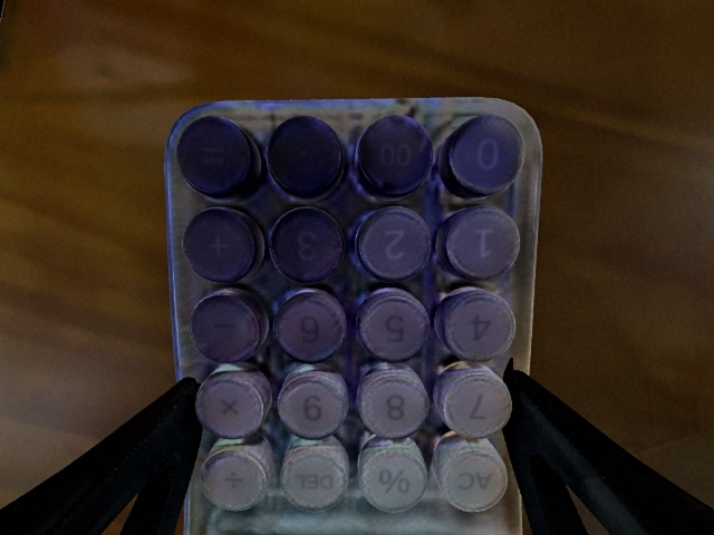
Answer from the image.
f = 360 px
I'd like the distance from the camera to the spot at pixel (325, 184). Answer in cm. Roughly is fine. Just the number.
8
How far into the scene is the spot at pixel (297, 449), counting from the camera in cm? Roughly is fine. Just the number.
9
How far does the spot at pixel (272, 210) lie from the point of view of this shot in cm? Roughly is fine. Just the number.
9
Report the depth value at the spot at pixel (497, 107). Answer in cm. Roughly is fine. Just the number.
9
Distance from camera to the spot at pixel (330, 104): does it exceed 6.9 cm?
yes
